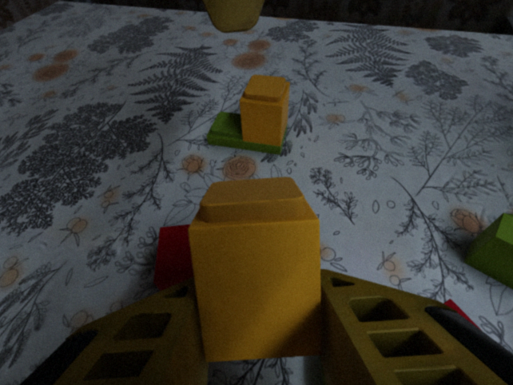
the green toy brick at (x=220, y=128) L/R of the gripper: left
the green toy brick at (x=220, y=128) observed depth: 241 millimetres
